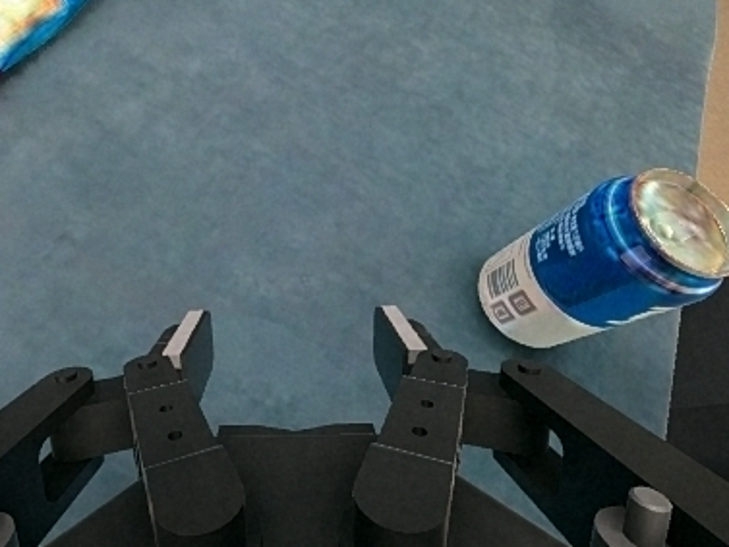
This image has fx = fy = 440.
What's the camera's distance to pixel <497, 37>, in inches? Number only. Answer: 17.1
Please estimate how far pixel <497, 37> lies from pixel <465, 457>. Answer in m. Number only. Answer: 0.371
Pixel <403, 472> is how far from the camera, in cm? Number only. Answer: 6.5
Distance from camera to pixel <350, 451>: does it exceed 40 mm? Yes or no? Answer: Yes.
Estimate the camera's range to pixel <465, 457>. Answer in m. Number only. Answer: 0.266
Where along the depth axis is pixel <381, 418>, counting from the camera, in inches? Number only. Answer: 10.1
